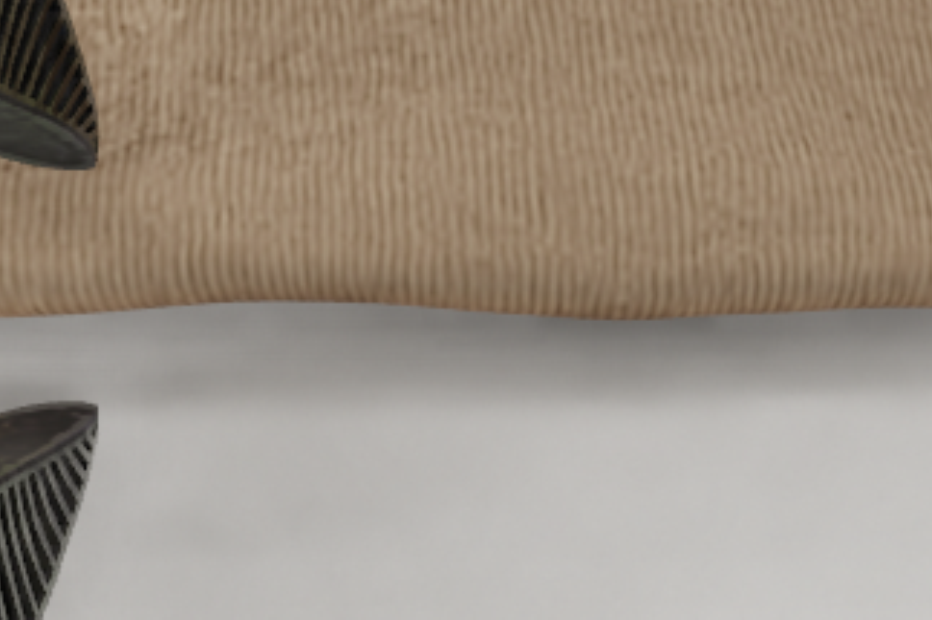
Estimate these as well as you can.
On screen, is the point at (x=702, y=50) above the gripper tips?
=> yes
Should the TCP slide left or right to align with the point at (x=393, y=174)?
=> right
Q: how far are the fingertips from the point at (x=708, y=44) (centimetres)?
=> about 10.7 centimetres
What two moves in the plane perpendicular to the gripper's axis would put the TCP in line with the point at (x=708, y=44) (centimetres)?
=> 9.4 centimetres right, 3.9 centimetres up
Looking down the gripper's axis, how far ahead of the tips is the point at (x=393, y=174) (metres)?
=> about 0.013 metres
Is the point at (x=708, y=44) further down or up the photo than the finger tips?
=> up
